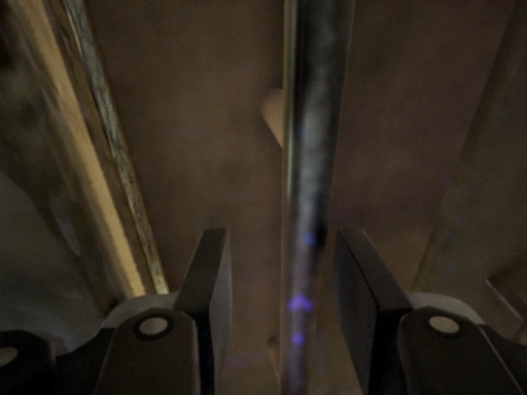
Q: gripper pushed 10 millimetres where it points... still short of the spot at pixel (478, 75)? (Y/N)
A: Y.
Q: If I want the fingers aimed exactly at the spot at pixel (276, 272), how do I shift them without going forward? Write numbers in words.
A: Left by zero millimetres, then down by twenty-seven millimetres.
Q: Where do I need to move, side to side and up and down, to be pointing at the spot at pixel (478, 75)? Write numbers in words.
A: Right by sixty-three millimetres, then up by forty-nine millimetres.
Q: 20 millimetres forward along the gripper axis — would that still leave it short of the spot at pixel (498, 86)? (Y/N)
A: Y.
Q: Would moving the gripper 90 millimetres in its pointing direction leave it still before the spot at pixel (276, 272)? (Y/N)
A: N.
Q: How far above or below the gripper's pointing line is the spot at pixel (498, 86) in the wrist camera image? Write numbers in words.
A: Up by forty-five millimetres.
Q: Which way is the spot at pixel (498, 86), left or right of the gripper jaws?
A: Right.
